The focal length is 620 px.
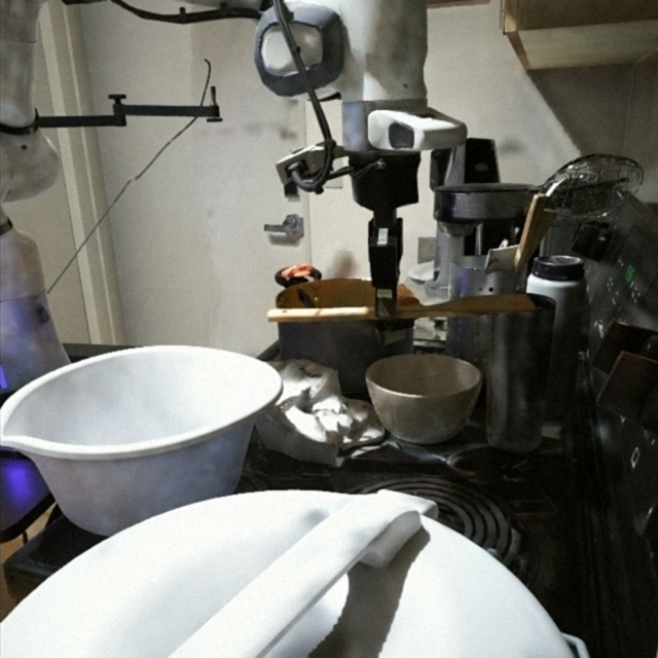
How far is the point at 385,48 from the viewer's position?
1.882ft

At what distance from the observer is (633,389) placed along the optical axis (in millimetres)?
426

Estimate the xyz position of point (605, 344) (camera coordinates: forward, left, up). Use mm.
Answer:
(491, -218, -13)

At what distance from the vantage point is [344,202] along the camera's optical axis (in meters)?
2.067

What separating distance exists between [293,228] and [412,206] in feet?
1.581

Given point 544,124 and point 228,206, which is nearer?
point 544,124

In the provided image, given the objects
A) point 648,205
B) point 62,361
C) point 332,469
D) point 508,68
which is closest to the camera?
point 332,469

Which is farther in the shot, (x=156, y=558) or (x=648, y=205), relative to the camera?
(x=648, y=205)

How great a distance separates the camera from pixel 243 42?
216.7 cm

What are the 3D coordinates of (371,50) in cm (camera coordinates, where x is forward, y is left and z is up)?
(57.7, -4.0, 25.8)

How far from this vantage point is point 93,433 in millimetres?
749

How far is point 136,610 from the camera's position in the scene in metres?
0.269

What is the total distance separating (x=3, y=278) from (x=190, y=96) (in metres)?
1.570

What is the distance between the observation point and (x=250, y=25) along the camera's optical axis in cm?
214.1

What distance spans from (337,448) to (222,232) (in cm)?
179.0

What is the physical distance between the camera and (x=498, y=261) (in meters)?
0.912

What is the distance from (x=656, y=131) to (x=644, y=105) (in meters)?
0.235
